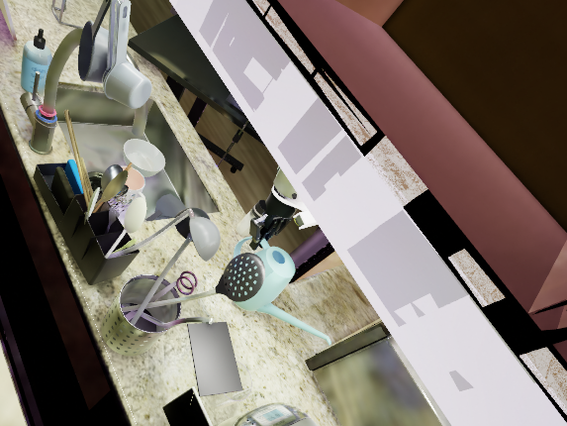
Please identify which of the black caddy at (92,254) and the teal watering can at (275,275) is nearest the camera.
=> Between the teal watering can at (275,275) and the black caddy at (92,254), the nearer to the camera turns out to be the black caddy.
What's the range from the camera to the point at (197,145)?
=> Along the camera's viewing axis, the point at (197,145) is 1247 mm out.
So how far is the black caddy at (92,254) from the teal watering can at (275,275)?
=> Taking depth into account, the black caddy at (92,254) and the teal watering can at (275,275) are 408 mm apart.
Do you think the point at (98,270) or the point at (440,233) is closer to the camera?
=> Between the point at (98,270) and the point at (440,233), the one that comes first in depth is the point at (440,233).
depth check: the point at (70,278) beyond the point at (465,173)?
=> yes
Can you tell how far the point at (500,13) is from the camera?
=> The estimated depth of the point at (500,13) from the camera is 449 mm.
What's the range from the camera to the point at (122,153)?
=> The z-distance from the camera to the point at (122,153) is 1211 mm.
